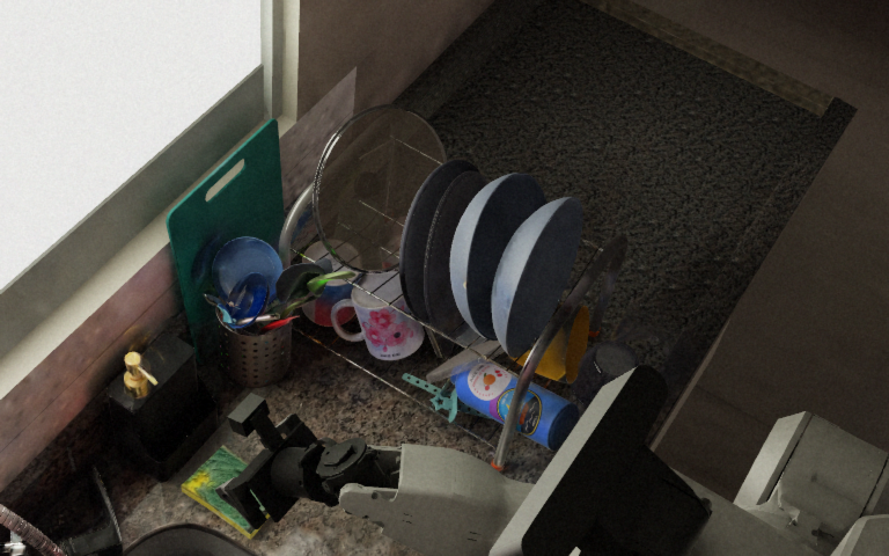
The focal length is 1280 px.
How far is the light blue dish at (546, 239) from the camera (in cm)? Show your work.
True span ~ 19.2 cm
Opposite edges: (503, 348), (563, 198)
Span in the image = sqrt((563 - 503)**2 + (348 - 198)**2) = 162 px
Distance from the camera = focal length * true span / span in the image = 1280 * 19.2 / 162 = 151.7 cm
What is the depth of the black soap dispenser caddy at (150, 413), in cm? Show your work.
True span ~ 15.1 cm
Opposite edges: (117, 450), (195, 365)
Span in the image = sqrt((195 - 117)**2 + (450 - 365)**2) = 115 px
Distance from the camera = focal length * true span / span in the image = 1280 * 15.1 / 115 = 168.1 cm
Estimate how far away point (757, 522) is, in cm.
91.2
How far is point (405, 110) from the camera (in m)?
1.622
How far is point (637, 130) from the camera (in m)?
2.116
